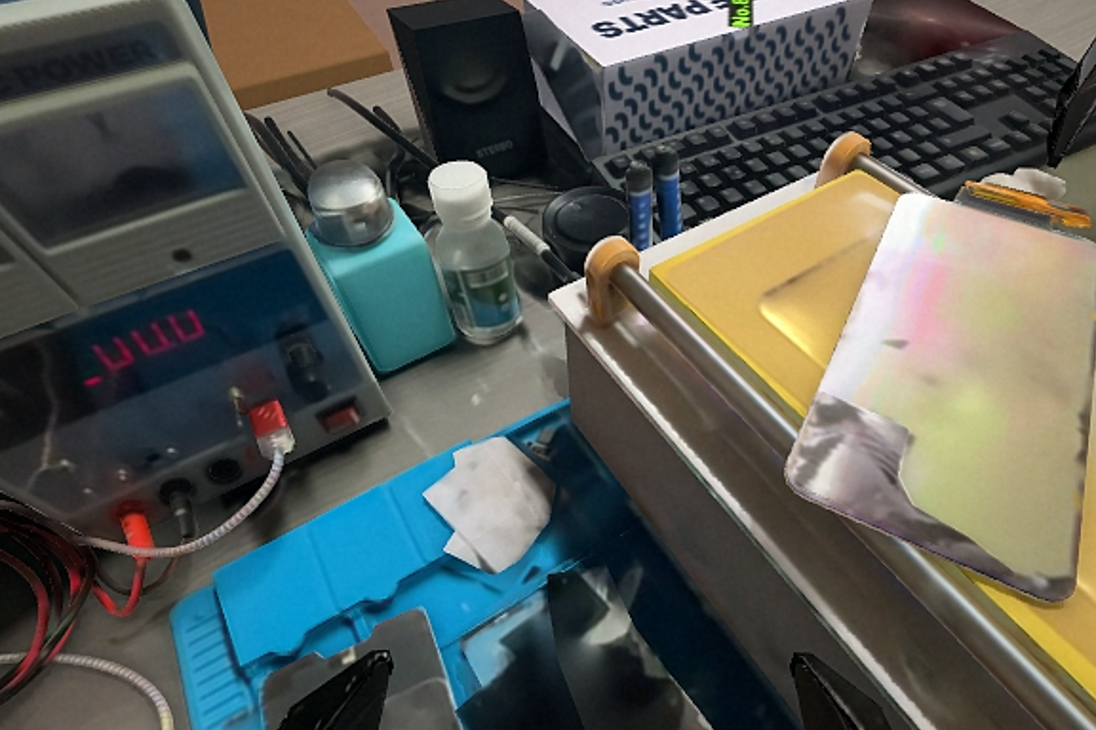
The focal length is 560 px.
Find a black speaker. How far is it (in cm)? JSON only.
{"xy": [470, 122], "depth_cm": 40.6}
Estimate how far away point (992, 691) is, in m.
0.151
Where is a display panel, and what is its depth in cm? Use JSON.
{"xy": [931, 390], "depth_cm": 17.0}
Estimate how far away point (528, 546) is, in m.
0.268
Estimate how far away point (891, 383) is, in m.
0.172
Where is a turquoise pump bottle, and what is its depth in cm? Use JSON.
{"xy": [389, 288], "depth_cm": 29.2}
